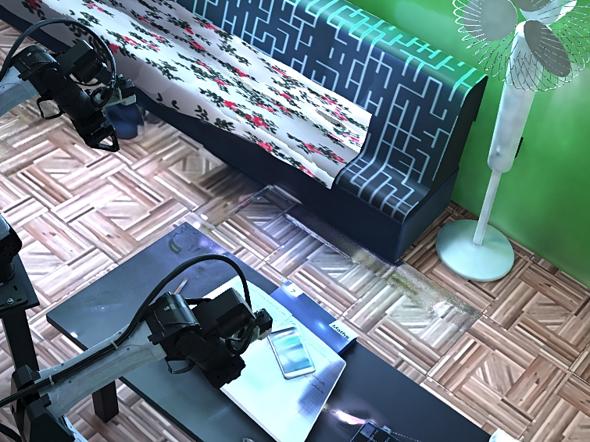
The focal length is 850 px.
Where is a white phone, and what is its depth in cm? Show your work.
Pixel: (287, 347)
Endpoints: (275, 357), (306, 344)
Size in pixels = √((306 − 275)² + (357 − 344)²) = 34 px
Real size ≈ 7.3 cm
Distance from the camera = focal length × real size ÷ size in pixels = 850 × 7.3 ÷ 34 = 182.5 cm
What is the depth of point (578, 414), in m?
2.437
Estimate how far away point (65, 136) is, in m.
2.880
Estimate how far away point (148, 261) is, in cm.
202.1
